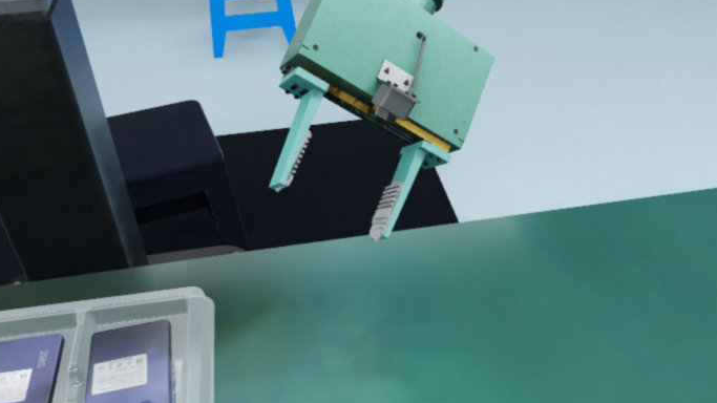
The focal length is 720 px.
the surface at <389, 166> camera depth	2.26 meters
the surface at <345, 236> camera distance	2.01 meters
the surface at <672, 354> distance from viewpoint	0.71 meters
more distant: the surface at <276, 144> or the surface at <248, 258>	the surface at <276, 144>
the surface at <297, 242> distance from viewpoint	1.99 meters
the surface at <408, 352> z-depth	0.72 meters
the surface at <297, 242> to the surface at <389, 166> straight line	0.44 meters
